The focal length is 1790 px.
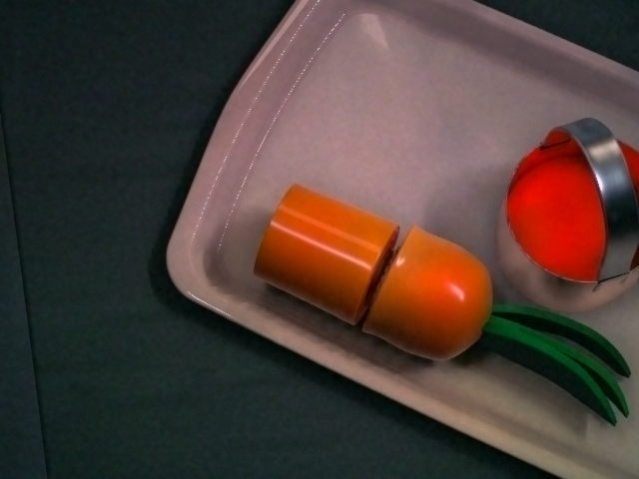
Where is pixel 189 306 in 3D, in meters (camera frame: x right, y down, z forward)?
(-0.046, 0.024, 0.639)

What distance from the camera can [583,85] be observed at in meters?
0.67

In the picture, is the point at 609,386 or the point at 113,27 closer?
the point at 609,386

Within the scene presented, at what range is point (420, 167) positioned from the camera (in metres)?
0.66

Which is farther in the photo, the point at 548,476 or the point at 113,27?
the point at 113,27

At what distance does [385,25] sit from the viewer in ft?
2.21

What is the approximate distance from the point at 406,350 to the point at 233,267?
7.2 centimetres

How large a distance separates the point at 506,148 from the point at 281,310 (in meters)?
0.10

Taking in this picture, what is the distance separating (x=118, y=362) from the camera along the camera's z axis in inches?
24.88

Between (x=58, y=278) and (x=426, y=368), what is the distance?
0.443 feet

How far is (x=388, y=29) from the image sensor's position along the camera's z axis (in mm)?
674

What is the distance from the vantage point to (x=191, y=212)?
0.64 m

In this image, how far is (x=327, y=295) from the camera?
0.61m

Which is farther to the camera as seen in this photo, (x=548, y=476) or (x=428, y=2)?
(x=428, y=2)

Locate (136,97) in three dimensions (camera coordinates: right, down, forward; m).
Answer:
(-0.068, -0.053, 0.666)

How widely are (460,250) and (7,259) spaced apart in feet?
0.54

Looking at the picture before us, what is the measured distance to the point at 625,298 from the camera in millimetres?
640
